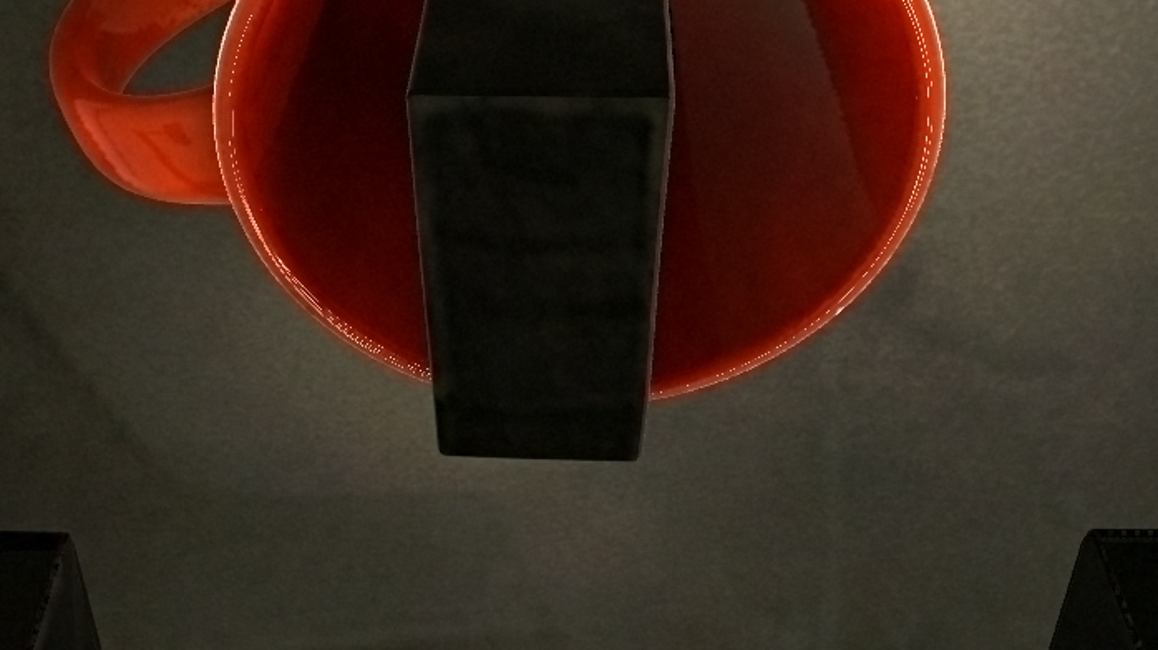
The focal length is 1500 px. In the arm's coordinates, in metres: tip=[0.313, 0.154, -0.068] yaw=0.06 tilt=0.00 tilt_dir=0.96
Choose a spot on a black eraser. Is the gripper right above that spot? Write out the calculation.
Black eraser: pixel (574, 15)
Where the gripper would land: (566, 284)
Offset right in the image ≈ 0.001 m
Offset up in the image ≈ 0.024 m
Image right, in the arm's axes = (cos(yaw), sin(yaw)) = (cos(0.06), sin(0.06)) = (0.998, 0.060)
Image up, in the arm's axes = (-sin(yaw), cos(yaw)) = (-0.060, 0.998)
Move = offset right × image right + offset up × image up = 0.001 × (0.998, 0.060) + 0.024 × (-0.060, 0.998) = (0.000, 0.024) m
New position = tip + move = (0.313, 0.154) + (0.000, 0.024) = (0.313, 0.178) m
Length of the move = √(0.000² + 0.024²) = 0.024 m
Lined up (within 0.02 m)? 0.024 ≥ 0.02, so no
